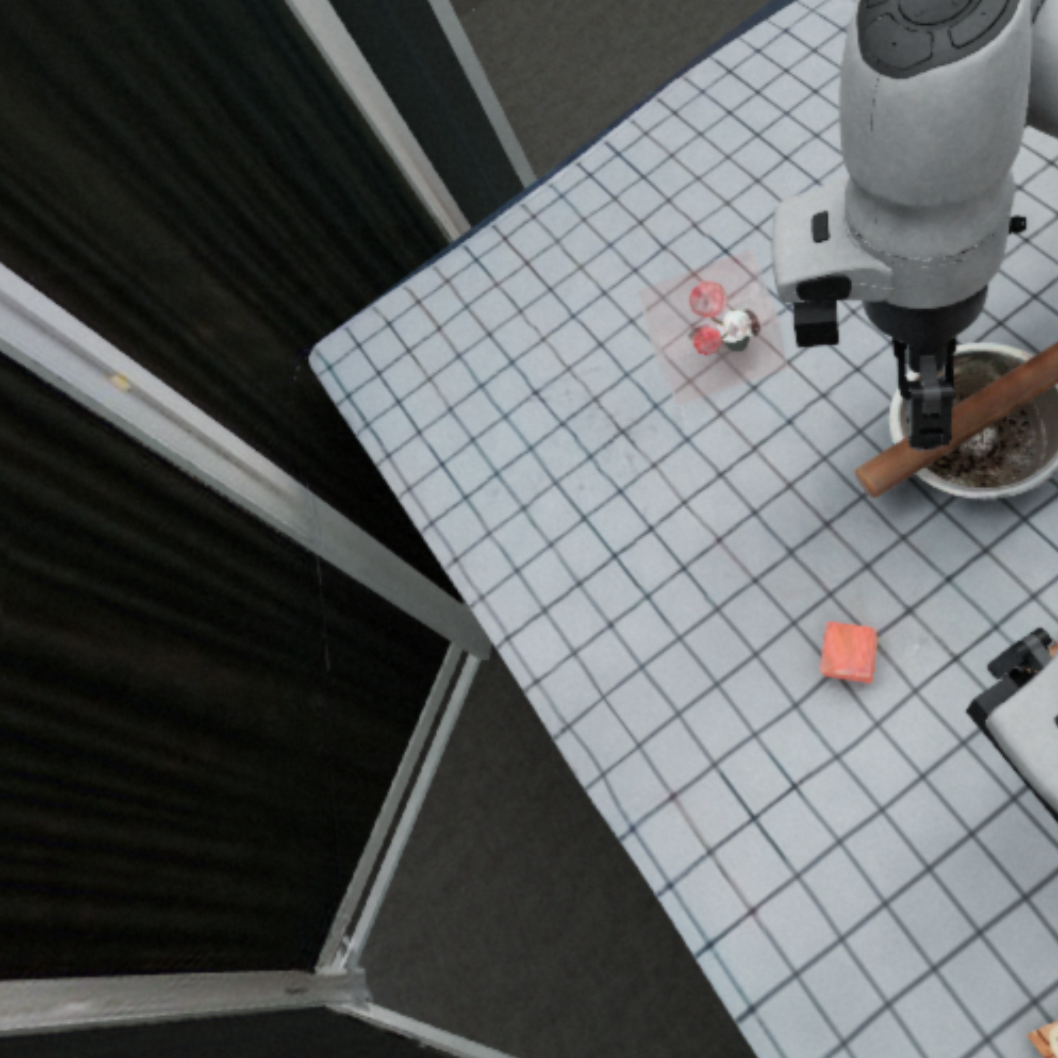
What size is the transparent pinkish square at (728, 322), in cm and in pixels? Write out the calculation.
Real span: about 10.9 cm
Edges: (653, 349), (774, 306)
Span in pixels = sqrt((774 - 653)^2 + (349 - 306)^2) = 128 px
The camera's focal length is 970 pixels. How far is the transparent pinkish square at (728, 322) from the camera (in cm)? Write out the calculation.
Depth = focal length * real span / span in pixels = 970 * 10.9 / 128 = 82.6 cm
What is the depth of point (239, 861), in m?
1.17
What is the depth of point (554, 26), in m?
2.29
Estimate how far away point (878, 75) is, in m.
0.43
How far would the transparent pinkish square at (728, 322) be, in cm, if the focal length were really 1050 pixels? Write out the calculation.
Depth = focal length * real span / span in pixels = 1050 * 10.9 / 128 = 89.4 cm
